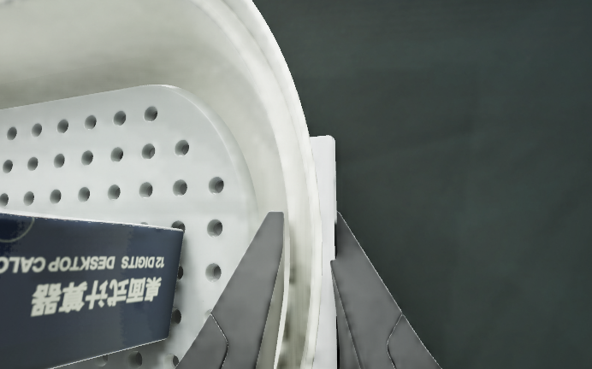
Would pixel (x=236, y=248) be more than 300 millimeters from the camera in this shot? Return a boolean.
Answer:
False
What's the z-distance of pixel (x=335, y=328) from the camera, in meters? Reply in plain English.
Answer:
The range from the camera to pixel (x=335, y=328) is 0.090 meters.
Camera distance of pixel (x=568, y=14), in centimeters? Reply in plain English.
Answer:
Pixel (x=568, y=14) appears at a camera distance of 15.1 centimeters.
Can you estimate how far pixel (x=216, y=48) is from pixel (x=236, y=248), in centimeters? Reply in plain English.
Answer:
The direct distance between pixel (x=236, y=248) and pixel (x=216, y=48) works out to 7.3 centimeters.
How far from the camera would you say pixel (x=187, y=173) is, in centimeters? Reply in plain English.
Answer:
Along the camera's viewing axis, pixel (x=187, y=173) is 16.3 centimeters out.
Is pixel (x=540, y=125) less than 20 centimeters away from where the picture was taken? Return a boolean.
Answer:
True
